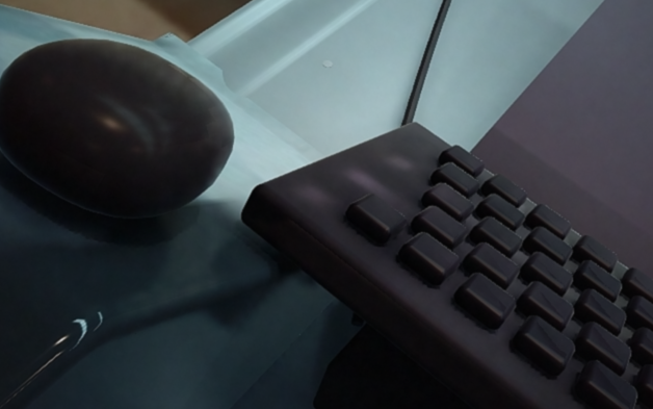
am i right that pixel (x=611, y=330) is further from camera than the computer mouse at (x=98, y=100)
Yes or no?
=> Yes
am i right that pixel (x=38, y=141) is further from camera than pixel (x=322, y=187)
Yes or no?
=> No
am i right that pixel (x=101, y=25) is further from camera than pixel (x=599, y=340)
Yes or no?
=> Yes
